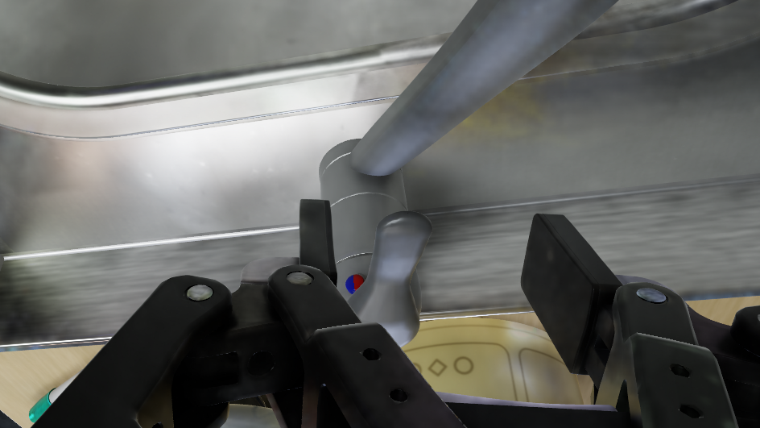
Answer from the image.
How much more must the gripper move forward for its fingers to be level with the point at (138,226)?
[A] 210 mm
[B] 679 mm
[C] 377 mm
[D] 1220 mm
[A]
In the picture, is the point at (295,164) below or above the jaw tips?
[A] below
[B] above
[B]
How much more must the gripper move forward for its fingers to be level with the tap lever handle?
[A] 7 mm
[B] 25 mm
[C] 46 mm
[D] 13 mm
[C]
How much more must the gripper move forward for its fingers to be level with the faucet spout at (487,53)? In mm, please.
11 mm
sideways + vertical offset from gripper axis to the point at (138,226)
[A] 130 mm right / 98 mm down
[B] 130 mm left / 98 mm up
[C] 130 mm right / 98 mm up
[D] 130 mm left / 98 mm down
[D]
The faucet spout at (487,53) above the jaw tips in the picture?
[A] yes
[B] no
[A]
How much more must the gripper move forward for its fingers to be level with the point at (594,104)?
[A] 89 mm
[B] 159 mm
[B]
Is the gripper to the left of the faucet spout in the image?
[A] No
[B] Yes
[B]
